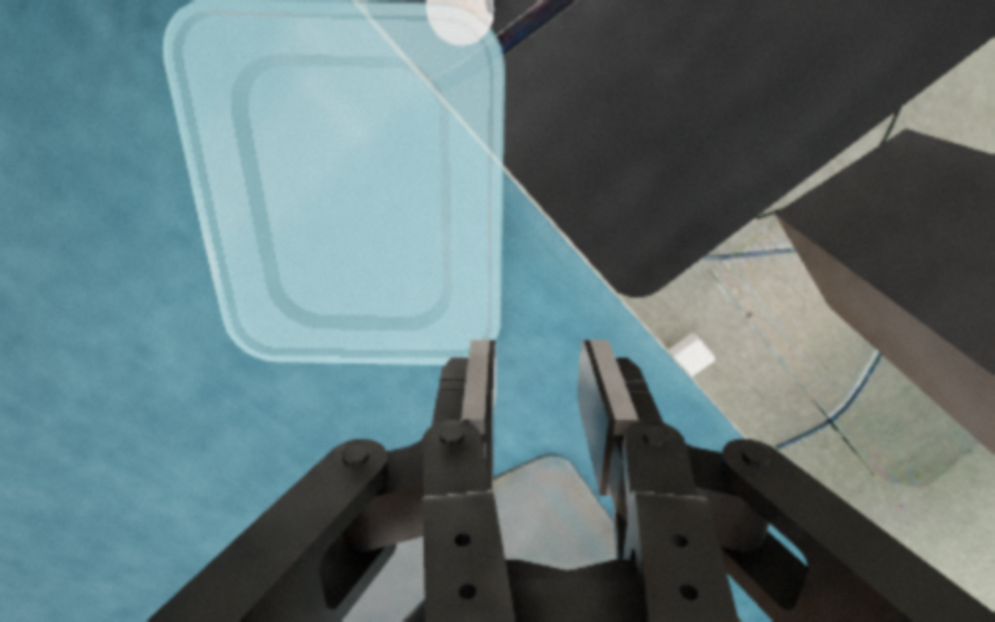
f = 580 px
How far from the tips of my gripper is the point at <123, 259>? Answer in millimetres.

Roughly 192 mm.

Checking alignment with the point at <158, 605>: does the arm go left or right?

Left.

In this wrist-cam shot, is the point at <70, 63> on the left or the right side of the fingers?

Left.

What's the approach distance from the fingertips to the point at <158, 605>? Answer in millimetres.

Roughly 93 mm.

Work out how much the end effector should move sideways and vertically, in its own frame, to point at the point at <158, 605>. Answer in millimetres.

Left: 211 mm; down: 223 mm.

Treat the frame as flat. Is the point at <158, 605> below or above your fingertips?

Below.

